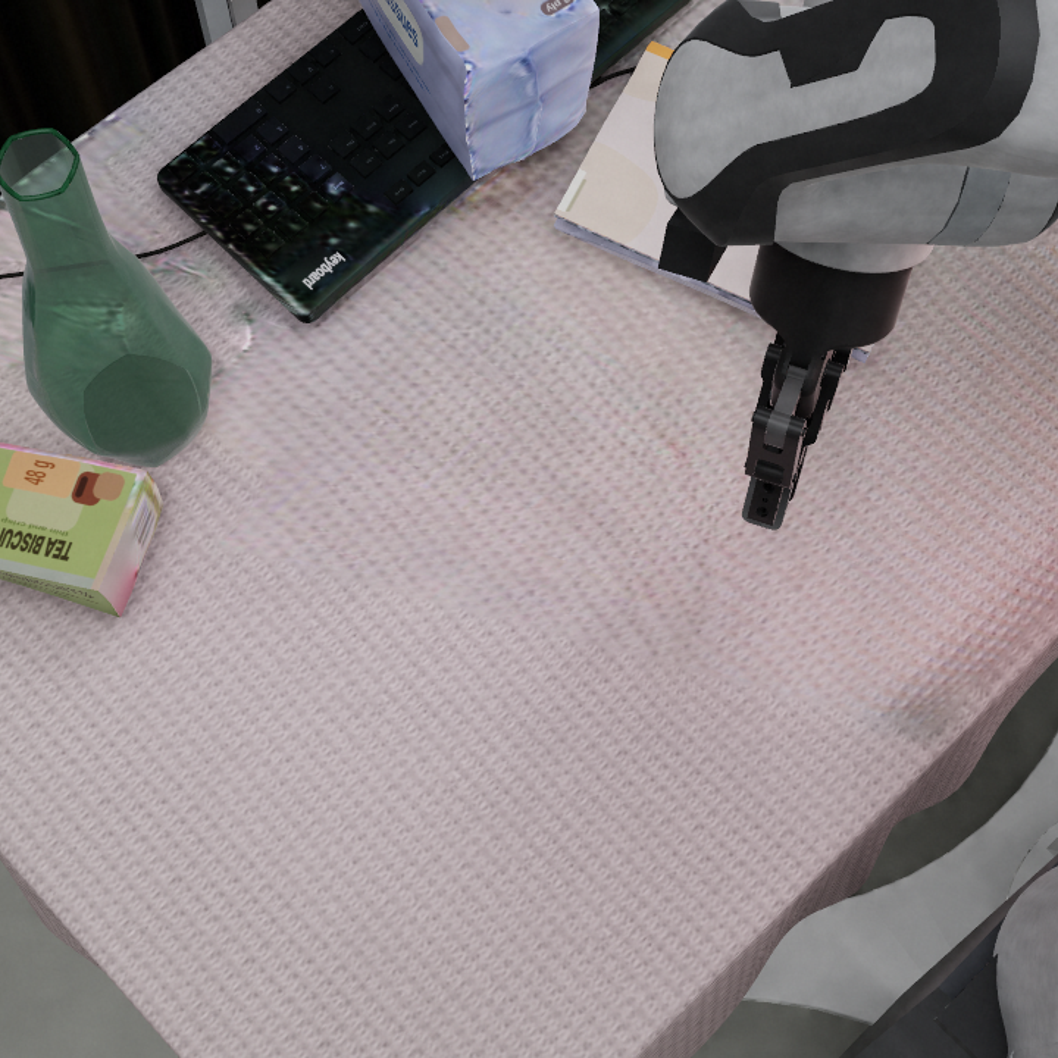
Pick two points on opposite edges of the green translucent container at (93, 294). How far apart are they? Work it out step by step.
True span: about 7.9 cm
Endpoints: (23, 341), (142, 263)
Apparent span = sqrt((142 - 23)^2 + (341 - 263)^2) = 142 px
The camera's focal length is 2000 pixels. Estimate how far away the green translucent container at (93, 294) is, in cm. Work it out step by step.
Distance from the camera = focal length * true span / apparent span = 2000 * 7.9 / 142 = 111.3 cm
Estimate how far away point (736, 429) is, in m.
1.185
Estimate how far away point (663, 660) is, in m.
1.132
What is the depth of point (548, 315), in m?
1.217
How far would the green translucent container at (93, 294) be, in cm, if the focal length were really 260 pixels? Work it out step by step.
Distance from the camera = focal length * true span / apparent span = 260 * 7.9 / 142 = 14.5 cm
